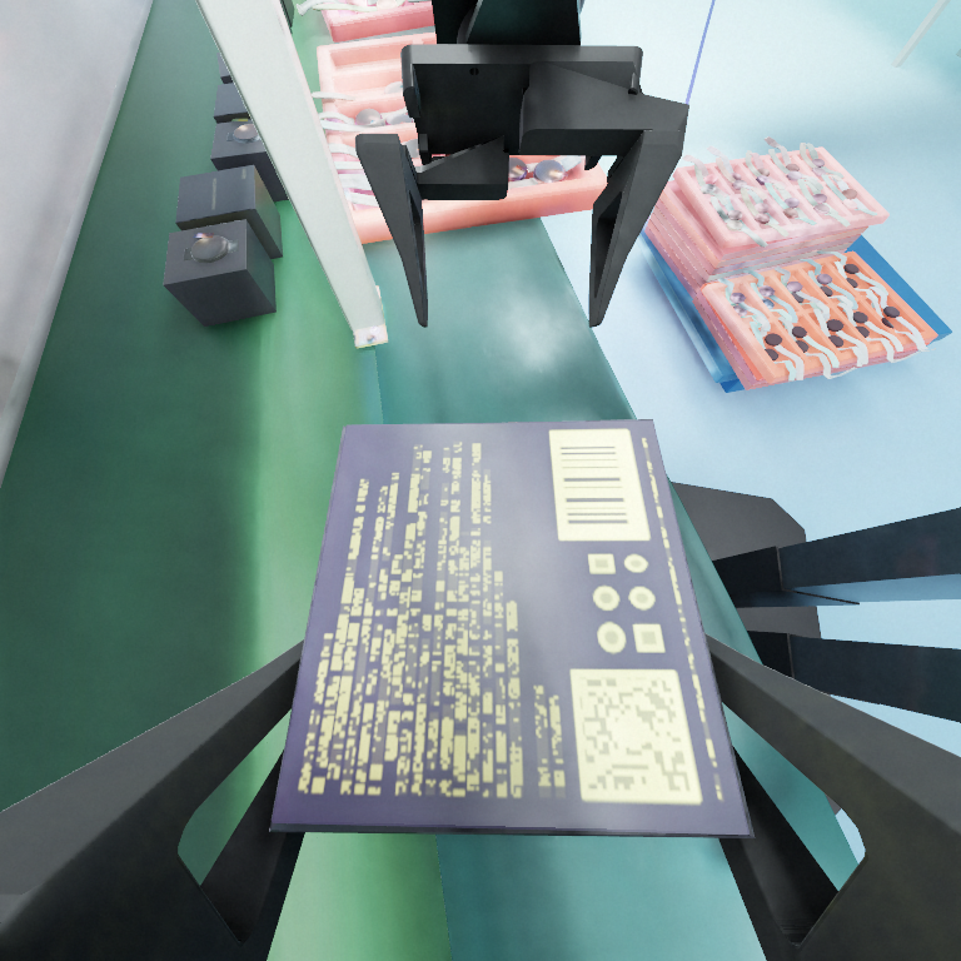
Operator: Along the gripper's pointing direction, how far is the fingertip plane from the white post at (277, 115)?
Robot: Roughly 22.6 cm.
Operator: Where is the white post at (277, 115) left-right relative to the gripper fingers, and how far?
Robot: Something like 15.1 cm left.
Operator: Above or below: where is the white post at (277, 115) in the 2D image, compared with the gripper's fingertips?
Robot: In the 2D image, the white post at (277, 115) is above the gripper's fingertips.
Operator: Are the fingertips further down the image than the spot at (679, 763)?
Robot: No.
